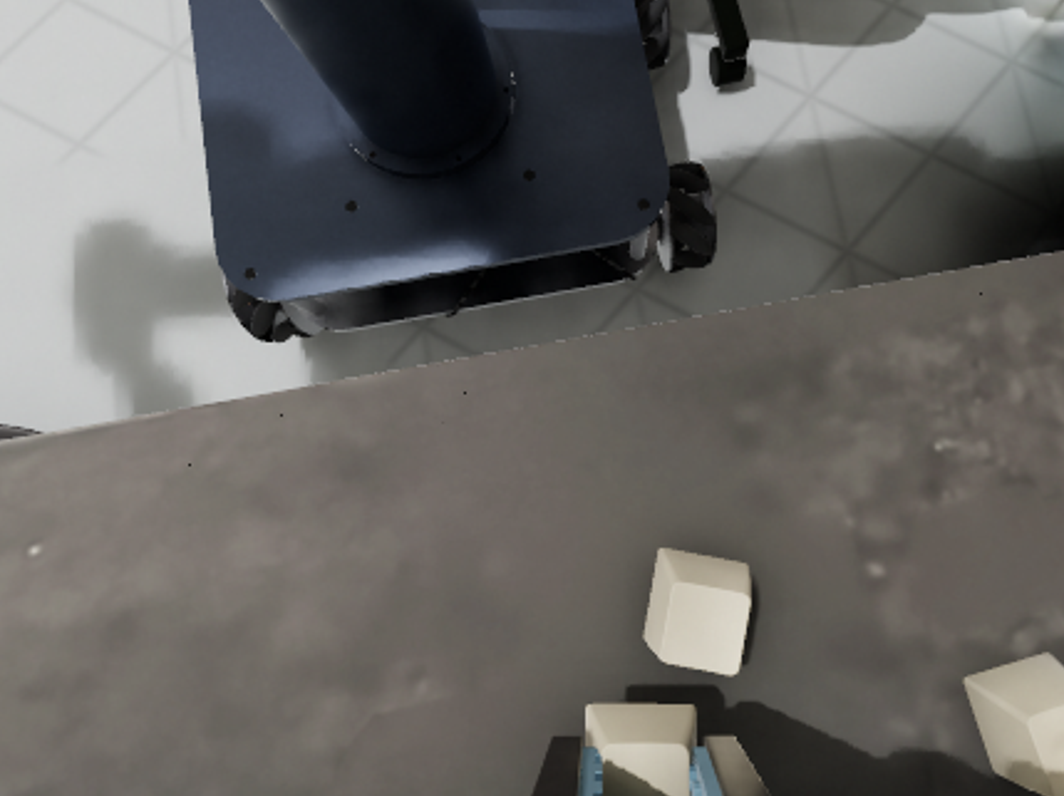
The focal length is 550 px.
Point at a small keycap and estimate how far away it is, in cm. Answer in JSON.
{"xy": [713, 636], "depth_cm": 9.9}
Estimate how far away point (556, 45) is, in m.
0.59
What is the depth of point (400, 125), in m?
0.51
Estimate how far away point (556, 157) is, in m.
0.58
